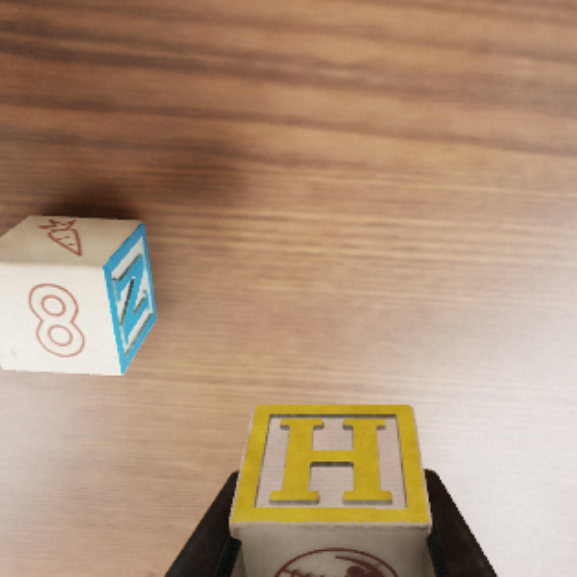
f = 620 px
Operator: Which object, the white block at <319, 504> or the surface at <240, 165>, has more distance to the camera?
Robot: The surface at <240, 165>.
Operator: Give me the depth of the surface at <532, 546>. (in mm)
Robot: 207 mm.
Operator: Guess how far the surface at <28, 489> is from the lens. (in mm)
Robot: 218 mm.
Operator: From where this photo was taken, how far away is the surface at <28, 134> in mm?
Robot: 163 mm.
Operator: which is nearer, the surface at <447, 281> or the surface at <292, 26>
Robot: The surface at <292, 26>.
Operator: Depth to the surface at <469, 233>, please. (in mm)
Robot: 160 mm.
Operator: Give an estimate of the distance between the surface at <28, 489> and the surface at <447, 281>. (in mm)
Robot: 161 mm.
Operator: Report the point-to-point distance between the surface at <28, 134> and the white block at <319, 504>. (in mm)
Robot: 121 mm.
